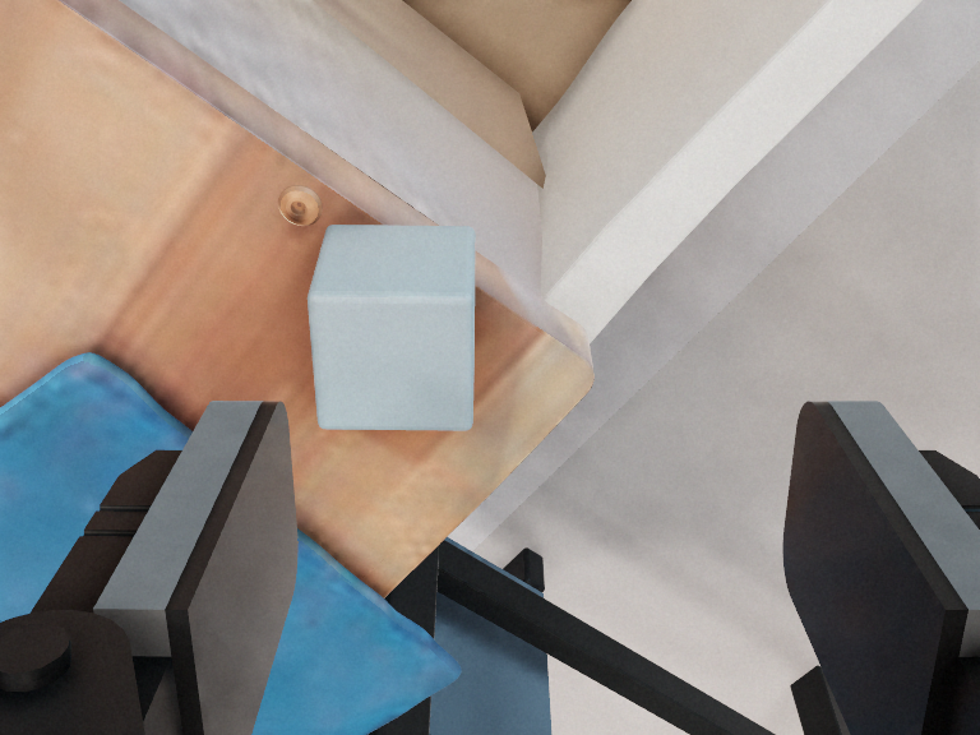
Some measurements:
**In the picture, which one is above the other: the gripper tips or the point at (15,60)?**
the point at (15,60)

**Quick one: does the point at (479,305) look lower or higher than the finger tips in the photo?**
higher

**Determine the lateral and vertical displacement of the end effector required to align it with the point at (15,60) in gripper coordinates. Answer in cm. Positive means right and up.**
[-7.5, 3.2]

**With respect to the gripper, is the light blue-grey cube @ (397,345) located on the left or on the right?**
left

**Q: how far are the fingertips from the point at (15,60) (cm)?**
11.0

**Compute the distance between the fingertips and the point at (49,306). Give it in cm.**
11.2

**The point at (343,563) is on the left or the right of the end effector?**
left

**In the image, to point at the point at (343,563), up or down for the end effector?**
down

